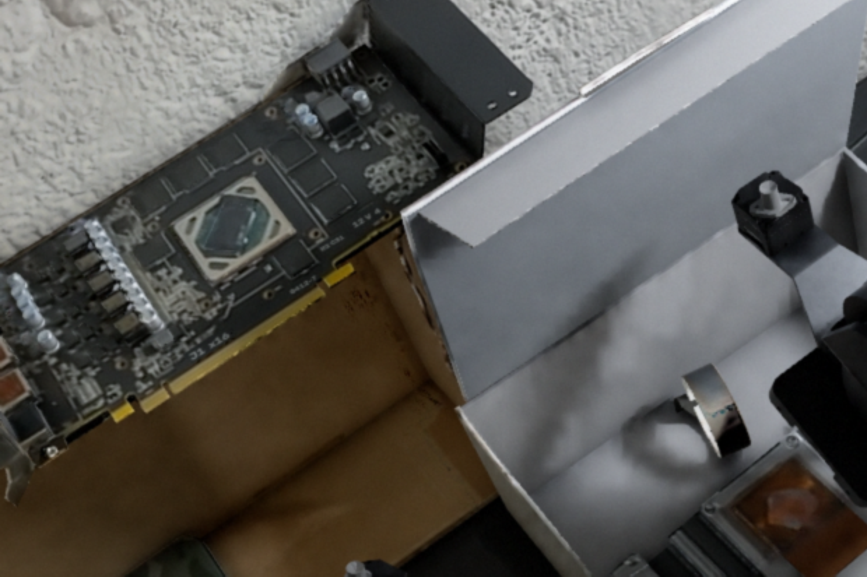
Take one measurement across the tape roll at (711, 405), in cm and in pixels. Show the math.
Real span: about 4.5 cm
Opposite edges: (688, 373), (729, 455)
Span in the image = sqrt((729 - 688)^2 + (455 - 373)^2) = 92 px
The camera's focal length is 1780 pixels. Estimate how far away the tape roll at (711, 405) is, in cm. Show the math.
Distance from the camera = focal length * real span / span in the image = 1780 * 4.5 / 92 = 87.1 cm
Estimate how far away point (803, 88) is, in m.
0.79
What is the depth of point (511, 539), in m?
0.91
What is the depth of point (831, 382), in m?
0.74
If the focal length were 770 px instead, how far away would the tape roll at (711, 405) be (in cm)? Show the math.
Distance from the camera = focal length * real span / span in the image = 770 * 4.5 / 92 = 37.7 cm
